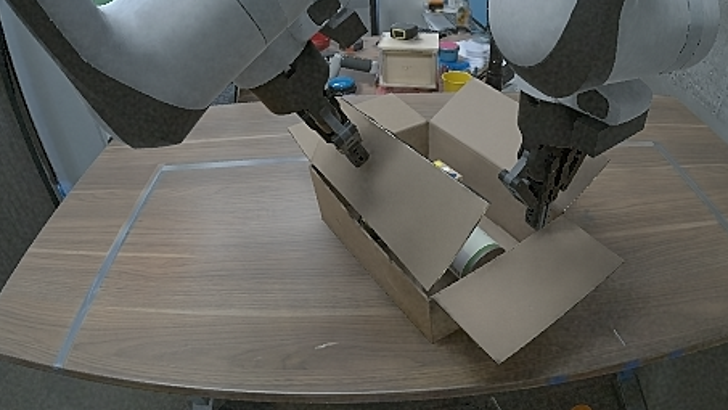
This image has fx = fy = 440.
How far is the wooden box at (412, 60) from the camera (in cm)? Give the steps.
Real size ≈ 14.4 cm
Edges: (379, 59), (436, 61)
Size in the image = √((436 − 379)² + (61 − 59)²) = 57 px
Distance from the camera = focal length × real size / size in the image = 440 × 14.4 / 57 = 111.2 cm
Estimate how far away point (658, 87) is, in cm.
116.0
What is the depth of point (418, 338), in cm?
49.1
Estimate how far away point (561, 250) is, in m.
0.466
